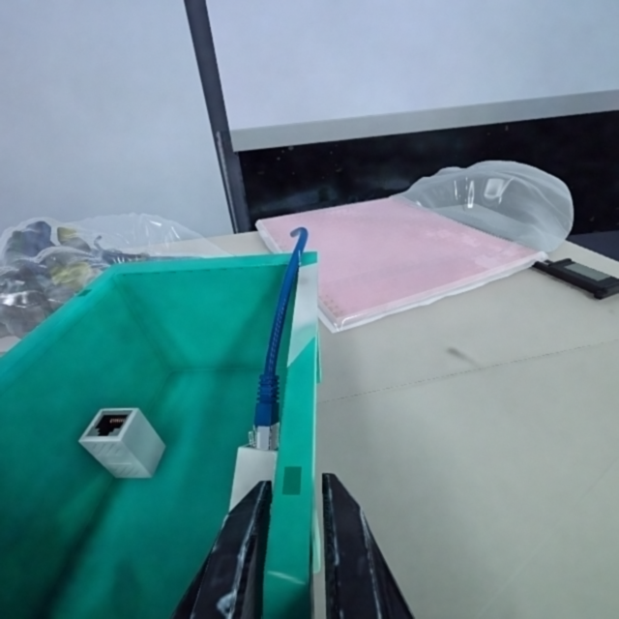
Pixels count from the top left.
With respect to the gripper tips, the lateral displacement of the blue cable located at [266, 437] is 1.4 centimeters left.
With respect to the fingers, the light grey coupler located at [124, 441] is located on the left.
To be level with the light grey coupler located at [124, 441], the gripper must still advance 3.8 centimeters.
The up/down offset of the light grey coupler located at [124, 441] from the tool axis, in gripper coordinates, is 1.9 centimeters down.
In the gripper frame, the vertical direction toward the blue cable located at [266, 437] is down.
